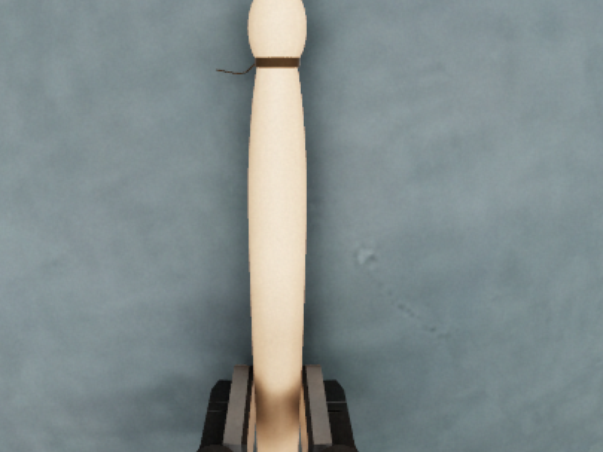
Compute the depth of the wooden drumstick @ x=282, y=21 in camera coordinates.
95 millimetres.
Length of the straight line joining the spot at pixel x=276, y=281 and the spot at pixel x=258, y=139?
38 millimetres or so.
I want to know how far the spot at pixel x=259, y=70 is from the camera.
The camera is 103 millimetres from the spot at pixel x=259, y=70.
The spot at pixel x=262, y=414 is how far from the camera?
140 millimetres from the camera.
Estimate the distance that separates the wooden drumstick @ x=282, y=21 and the spot at pixel x=285, y=95.
The distance is about 18 millimetres.
